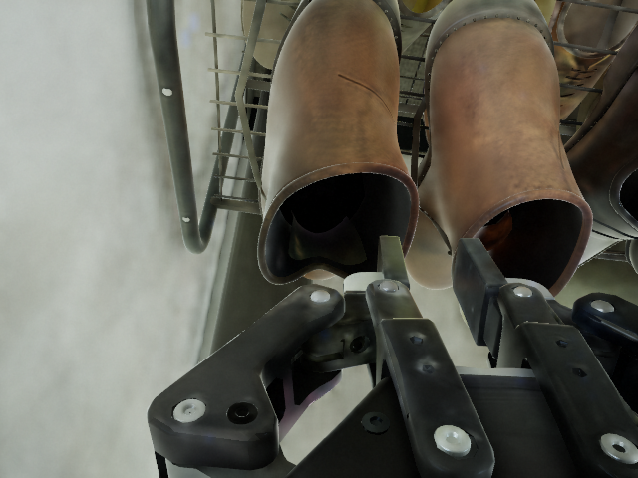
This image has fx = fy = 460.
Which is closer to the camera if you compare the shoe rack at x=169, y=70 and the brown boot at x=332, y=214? The shoe rack is nearer the lens.
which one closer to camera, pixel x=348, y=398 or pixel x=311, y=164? It looks like pixel x=311, y=164 is nearer.
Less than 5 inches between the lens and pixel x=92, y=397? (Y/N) N
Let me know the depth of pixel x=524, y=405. The camera is 3 inches from pixel x=524, y=405.
